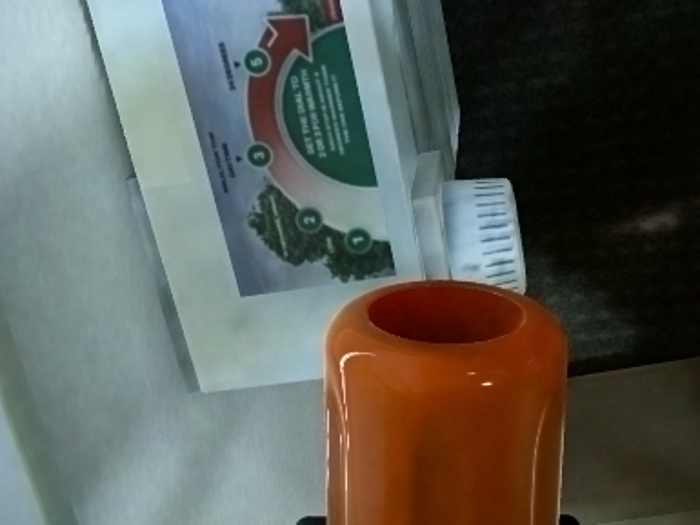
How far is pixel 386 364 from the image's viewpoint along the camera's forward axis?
0.374ft

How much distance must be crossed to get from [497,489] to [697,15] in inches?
37.76

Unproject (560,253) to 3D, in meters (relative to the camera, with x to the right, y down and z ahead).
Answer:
(0.236, -0.010, 1.090)

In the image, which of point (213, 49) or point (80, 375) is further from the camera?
point (213, 49)

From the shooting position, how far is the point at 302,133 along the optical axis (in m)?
0.435

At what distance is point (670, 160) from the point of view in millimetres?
1033

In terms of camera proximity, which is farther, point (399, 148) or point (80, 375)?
point (399, 148)

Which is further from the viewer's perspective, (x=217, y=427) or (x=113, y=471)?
(x=217, y=427)

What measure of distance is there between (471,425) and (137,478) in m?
0.344

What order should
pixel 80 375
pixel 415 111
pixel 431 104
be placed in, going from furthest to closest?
pixel 431 104
pixel 415 111
pixel 80 375

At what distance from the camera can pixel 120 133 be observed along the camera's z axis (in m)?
0.460

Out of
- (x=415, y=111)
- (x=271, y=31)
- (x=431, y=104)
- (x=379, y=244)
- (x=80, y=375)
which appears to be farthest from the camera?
(x=431, y=104)

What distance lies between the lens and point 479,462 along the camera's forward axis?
0.114 meters

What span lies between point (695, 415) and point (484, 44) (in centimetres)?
42.5

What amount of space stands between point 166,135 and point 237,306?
0.089m

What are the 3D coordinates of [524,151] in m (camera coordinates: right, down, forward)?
(0.189, -0.120, 1.050)

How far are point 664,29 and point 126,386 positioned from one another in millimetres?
749

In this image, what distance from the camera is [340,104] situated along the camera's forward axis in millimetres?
427

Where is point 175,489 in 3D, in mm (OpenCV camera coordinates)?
(-82, 106, 471)

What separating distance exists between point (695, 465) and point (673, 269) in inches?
11.08

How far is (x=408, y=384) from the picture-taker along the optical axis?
0.112m

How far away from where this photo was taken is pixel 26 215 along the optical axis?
14.39 inches

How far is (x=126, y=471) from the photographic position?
42.2 centimetres
